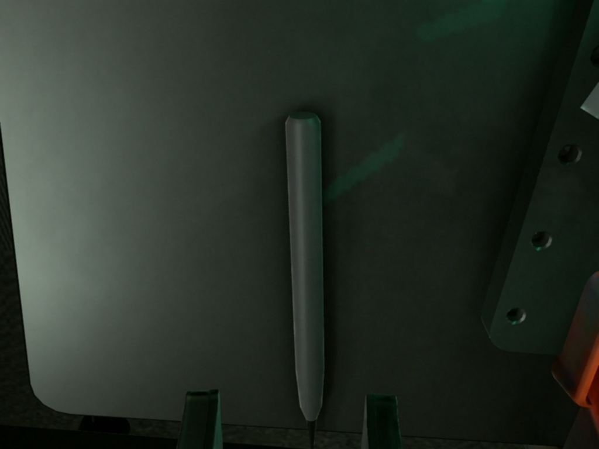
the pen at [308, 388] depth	7.5 inches
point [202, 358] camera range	7.7 inches
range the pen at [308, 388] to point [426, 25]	4.4 inches
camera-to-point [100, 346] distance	7.6 inches
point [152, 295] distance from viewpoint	7.2 inches
